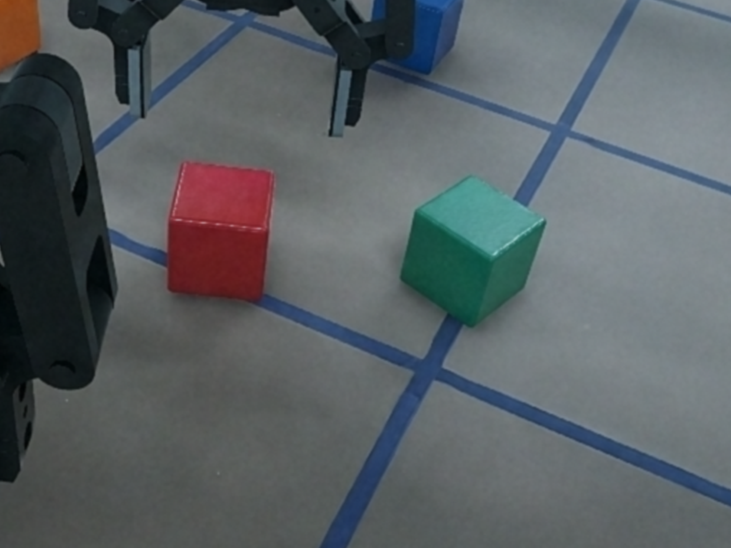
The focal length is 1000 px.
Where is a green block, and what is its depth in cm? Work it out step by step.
Pixel: (495, 242)
Edge pixels: (436, 304), (503, 193)
Apparent span = √((503 − 436)² + (304 − 193)²) = 130 px
True span ≈ 6.7 cm
Depth = focal length × true span / apparent span = 1000 × 6.7 / 130 = 51.5 cm
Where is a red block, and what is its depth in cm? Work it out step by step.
Pixel: (209, 209)
Edge pixels: (211, 297), (225, 165)
Apparent span = √((225 − 211)² + (297 − 165)²) = 133 px
True span ≈ 6.7 cm
Depth = focal length × true span / apparent span = 1000 × 6.7 / 133 = 50.4 cm
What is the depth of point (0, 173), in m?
0.159
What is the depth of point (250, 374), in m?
0.480
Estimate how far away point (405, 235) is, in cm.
56.7
